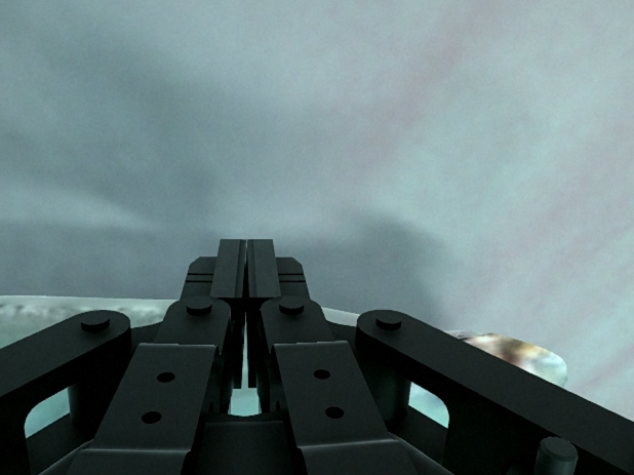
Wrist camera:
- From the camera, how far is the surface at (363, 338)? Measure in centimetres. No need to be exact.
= 11
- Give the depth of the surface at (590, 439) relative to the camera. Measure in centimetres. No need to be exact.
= 9
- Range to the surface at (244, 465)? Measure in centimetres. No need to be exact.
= 8
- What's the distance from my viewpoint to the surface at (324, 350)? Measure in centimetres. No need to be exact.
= 9
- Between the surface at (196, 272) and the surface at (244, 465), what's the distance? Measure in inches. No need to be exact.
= 3
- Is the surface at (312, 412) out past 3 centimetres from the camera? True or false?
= true
